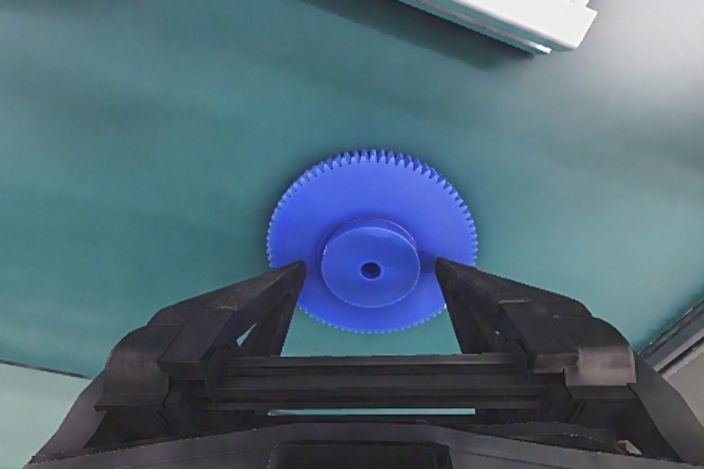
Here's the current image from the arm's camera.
**Question:** how far in front of the tool tip is point (3,229), along the approach
(A) 5 in
(B) 9 in
(C) 2 in
(D) 1 in
**Answer:** D

**Question:** From where this photo was taken, how far away is point (6,16)?
(A) 3 in
(B) 1 in
(C) 5 in
**Answer:** C

**Question:** Looking at the image, is point (6,16) situated on the gripper's left or right?
(A) left
(B) right
**Answer:** A

